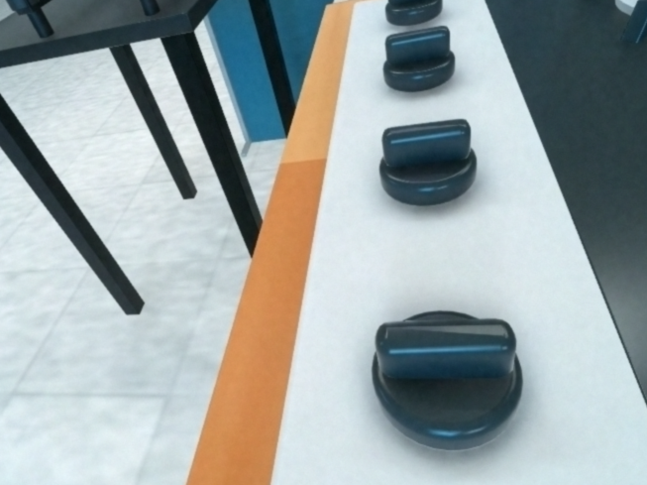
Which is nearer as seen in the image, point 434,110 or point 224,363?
point 224,363

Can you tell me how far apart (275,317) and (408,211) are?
53 millimetres

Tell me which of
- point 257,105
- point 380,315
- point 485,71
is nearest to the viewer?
point 380,315

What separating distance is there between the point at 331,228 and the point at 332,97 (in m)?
0.10

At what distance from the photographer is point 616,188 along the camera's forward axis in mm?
140

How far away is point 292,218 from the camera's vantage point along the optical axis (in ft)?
0.56

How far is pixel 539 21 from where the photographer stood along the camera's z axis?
0.761ft

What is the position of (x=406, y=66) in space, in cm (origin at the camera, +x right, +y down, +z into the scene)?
(3.5, -7.4, 20.5)

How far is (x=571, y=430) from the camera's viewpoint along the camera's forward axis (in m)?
0.09

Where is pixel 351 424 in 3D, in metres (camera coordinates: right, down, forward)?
(0.006, 0.040, 0.103)

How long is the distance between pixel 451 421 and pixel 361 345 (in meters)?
0.03

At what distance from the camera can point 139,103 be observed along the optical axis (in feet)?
3.27

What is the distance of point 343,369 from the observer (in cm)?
11.4

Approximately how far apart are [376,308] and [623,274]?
60 millimetres

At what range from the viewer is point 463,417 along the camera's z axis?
91 mm

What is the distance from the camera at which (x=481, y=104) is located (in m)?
0.19

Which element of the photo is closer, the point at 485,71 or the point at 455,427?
the point at 455,427

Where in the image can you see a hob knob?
(423, 394)
